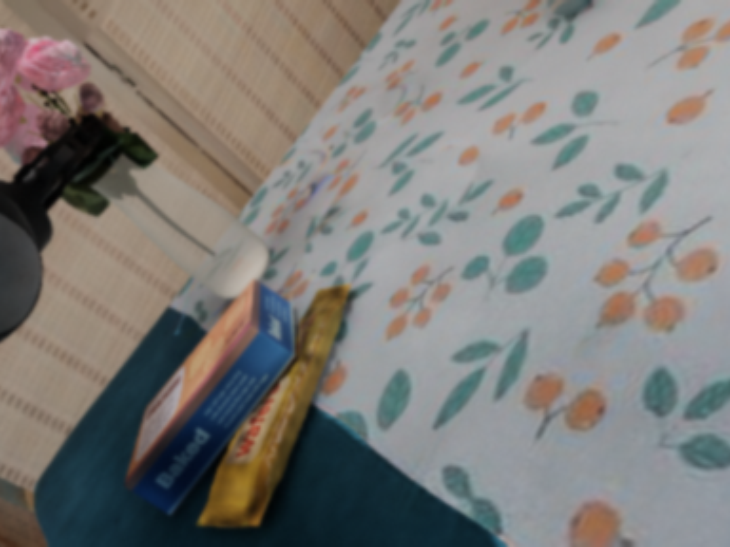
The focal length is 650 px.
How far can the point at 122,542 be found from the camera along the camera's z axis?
0.56 m

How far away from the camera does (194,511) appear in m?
0.52

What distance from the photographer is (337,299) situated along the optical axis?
0.55 m

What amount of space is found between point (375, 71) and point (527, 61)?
0.30 meters

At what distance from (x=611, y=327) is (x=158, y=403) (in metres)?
0.40

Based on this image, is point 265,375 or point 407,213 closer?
point 265,375

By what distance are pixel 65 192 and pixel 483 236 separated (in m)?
0.44

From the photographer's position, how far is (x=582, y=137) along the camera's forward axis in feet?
1.59

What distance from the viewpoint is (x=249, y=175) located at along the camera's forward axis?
1.09 meters

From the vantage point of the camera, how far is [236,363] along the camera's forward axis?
0.52m

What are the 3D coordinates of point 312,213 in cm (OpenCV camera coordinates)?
(-5.9, -6.7, 72.2)

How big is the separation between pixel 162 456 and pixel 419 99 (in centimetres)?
45.3

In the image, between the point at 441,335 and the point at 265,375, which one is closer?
the point at 441,335

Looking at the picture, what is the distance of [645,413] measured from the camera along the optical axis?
321mm

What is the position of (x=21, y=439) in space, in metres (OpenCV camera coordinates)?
(-0.541, 0.263, 0.998)

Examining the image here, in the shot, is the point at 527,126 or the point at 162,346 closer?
the point at 527,126

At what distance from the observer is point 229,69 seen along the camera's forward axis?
3.394ft
